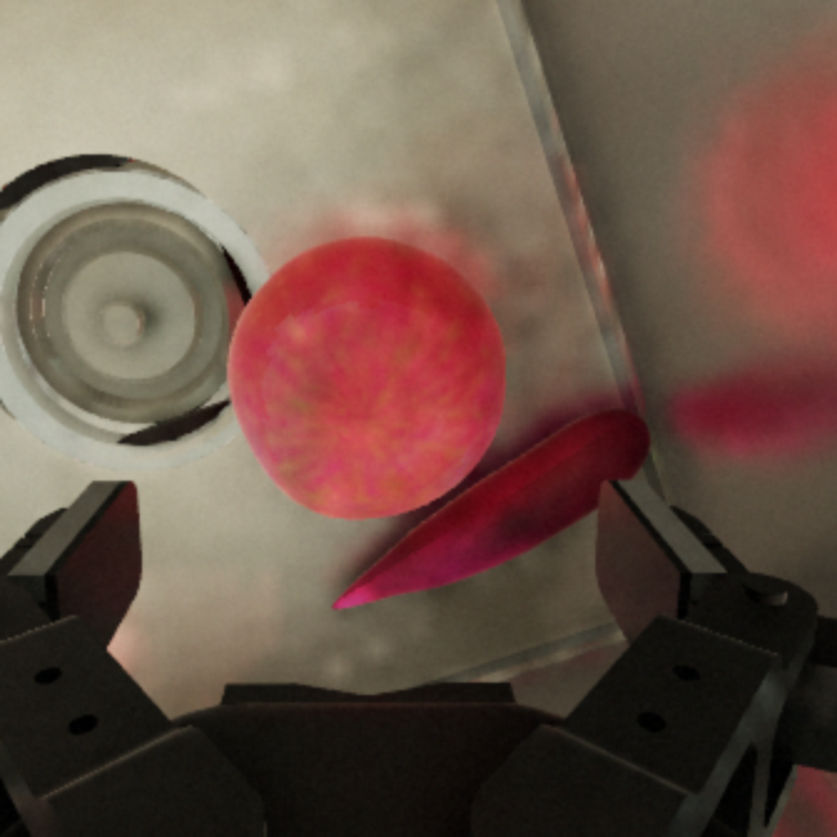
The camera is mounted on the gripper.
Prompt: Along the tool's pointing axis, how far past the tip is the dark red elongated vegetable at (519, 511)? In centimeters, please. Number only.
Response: 10.6

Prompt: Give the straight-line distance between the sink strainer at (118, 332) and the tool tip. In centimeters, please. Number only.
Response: 15.2

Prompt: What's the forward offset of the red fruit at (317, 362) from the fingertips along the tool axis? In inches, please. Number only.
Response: 2.4

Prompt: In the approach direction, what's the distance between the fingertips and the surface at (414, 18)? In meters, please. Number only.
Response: 0.131

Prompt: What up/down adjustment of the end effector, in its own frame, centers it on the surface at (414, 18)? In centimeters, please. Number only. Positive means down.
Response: -11.5

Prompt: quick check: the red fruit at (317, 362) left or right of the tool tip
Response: left

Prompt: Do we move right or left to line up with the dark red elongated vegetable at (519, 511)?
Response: right

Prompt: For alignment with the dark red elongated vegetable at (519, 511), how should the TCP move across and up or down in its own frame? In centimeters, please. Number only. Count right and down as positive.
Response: (5.1, 4.7)

